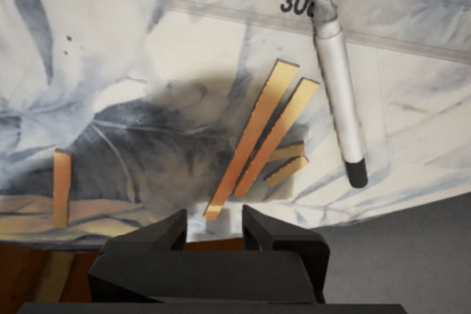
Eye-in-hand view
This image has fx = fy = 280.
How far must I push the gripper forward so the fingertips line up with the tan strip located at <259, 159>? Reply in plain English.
1.9 centimetres from the fingertips.
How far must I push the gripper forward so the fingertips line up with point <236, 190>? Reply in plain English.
2.8 centimetres from the fingertips.
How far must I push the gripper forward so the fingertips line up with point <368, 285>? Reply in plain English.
3.7 centimetres from the fingertips.
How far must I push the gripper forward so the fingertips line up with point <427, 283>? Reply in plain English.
2.6 centimetres from the fingertips.
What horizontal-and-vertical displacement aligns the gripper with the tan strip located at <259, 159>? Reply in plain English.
2.9 centimetres right and 3.0 centimetres up in the gripper's frame.
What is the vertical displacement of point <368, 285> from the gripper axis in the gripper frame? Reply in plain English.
Target offset 9.4 centimetres down.
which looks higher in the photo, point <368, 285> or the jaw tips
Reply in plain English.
The jaw tips are higher in the photo.
